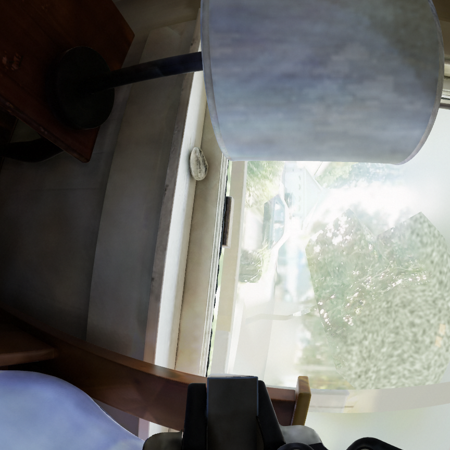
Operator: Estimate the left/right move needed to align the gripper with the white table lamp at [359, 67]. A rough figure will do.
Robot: right 12 centimetres
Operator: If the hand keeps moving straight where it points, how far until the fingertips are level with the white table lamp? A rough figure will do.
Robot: approximately 8 centimetres
